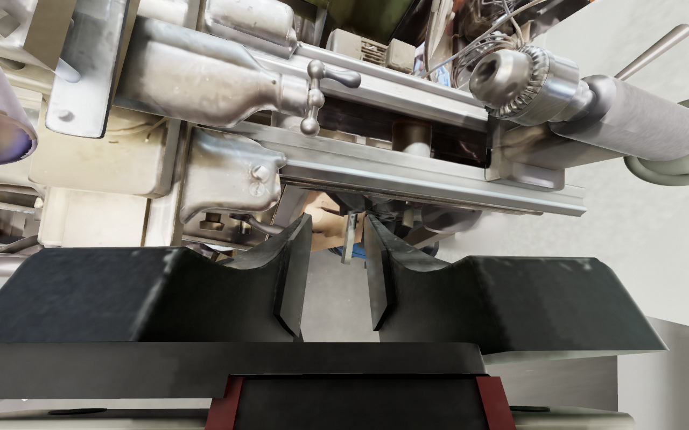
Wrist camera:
Where along the depth axis is the grey tailstock at (x=591, y=115), counting from the camera? No need to be exact. Estimated at 20 cm.
Estimate the camera's range to point (x=149, y=54). No need to be exact. Around 15 cm.
Distance of point (x=558, y=321) from the lens? No need to be exact. Its depth is about 3 cm.
